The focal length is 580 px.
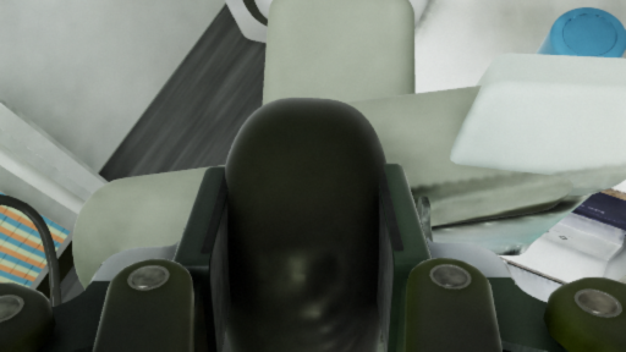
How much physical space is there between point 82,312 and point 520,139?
0.13 m

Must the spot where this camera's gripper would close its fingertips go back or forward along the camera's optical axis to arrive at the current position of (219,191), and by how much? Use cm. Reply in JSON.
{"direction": "back", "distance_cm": 1.7}

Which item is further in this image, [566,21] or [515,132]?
[566,21]

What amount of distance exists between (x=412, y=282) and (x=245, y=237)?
0.04 m

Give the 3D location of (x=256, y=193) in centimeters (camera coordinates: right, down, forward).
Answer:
(-1.0, 0.3, 10.7)

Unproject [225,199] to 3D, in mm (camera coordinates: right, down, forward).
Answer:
(-16, 4, 109)

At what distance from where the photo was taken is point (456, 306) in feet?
0.25

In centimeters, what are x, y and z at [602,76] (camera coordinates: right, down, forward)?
(8.9, -3.1, 18.1)

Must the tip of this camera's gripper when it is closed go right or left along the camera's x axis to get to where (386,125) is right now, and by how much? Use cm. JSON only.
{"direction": "right", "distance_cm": 2.4}

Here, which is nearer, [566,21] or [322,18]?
[322,18]

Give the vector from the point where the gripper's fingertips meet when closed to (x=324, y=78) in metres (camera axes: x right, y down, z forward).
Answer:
(0.007, -0.049, 0.130)

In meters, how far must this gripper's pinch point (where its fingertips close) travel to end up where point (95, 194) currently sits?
0.05

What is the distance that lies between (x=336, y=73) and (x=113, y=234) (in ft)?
0.48

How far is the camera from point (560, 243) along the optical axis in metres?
0.77

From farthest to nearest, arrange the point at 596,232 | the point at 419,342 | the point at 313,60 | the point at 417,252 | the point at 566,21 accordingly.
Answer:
the point at 596,232
the point at 566,21
the point at 313,60
the point at 417,252
the point at 419,342

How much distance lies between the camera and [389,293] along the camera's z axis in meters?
0.10

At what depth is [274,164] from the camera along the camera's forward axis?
0.11m

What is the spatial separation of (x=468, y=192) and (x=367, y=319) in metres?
0.07

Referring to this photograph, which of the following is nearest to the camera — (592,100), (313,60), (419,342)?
(419,342)

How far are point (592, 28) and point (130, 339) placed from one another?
473 mm

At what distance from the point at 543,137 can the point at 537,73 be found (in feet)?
0.08

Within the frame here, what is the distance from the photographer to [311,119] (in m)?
0.12

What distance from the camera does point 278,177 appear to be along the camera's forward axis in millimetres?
106

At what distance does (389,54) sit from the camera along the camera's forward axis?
261 mm

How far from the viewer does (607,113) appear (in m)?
0.17

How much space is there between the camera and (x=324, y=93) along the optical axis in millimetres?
257

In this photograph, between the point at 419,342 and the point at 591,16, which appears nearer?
the point at 419,342
